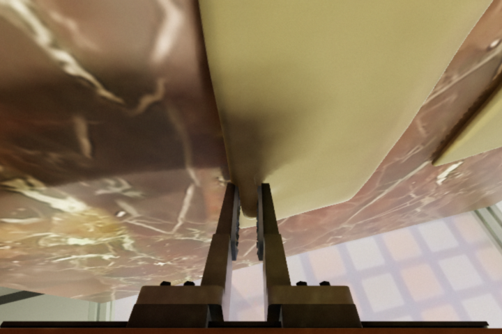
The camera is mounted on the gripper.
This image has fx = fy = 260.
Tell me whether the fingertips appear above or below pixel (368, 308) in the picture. Above.
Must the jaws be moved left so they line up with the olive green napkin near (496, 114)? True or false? False.
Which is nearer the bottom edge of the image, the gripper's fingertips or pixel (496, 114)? The gripper's fingertips.
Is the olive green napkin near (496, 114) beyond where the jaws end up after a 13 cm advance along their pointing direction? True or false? False.
